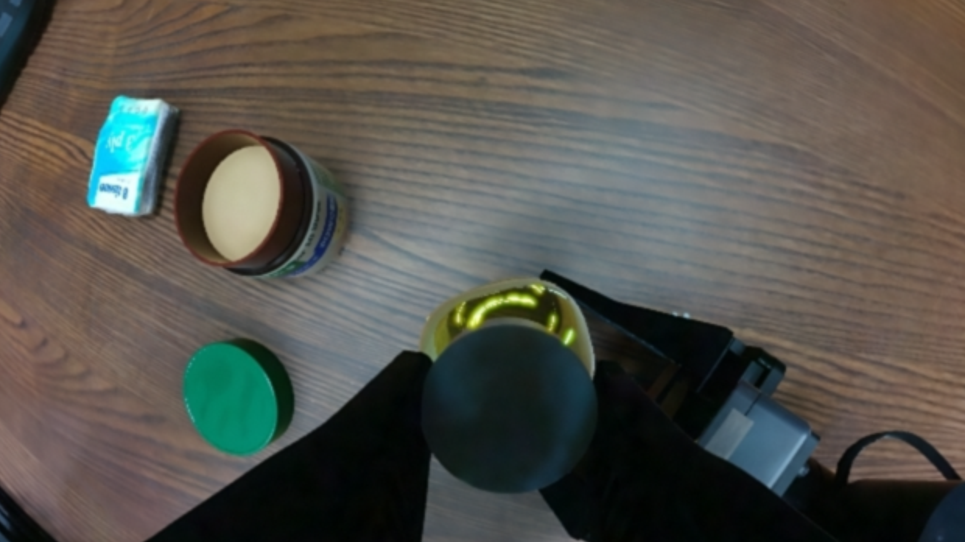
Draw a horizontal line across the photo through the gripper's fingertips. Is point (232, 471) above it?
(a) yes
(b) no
b
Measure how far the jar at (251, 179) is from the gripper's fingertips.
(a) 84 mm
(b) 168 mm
b
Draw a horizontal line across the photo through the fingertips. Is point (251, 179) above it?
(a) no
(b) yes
b
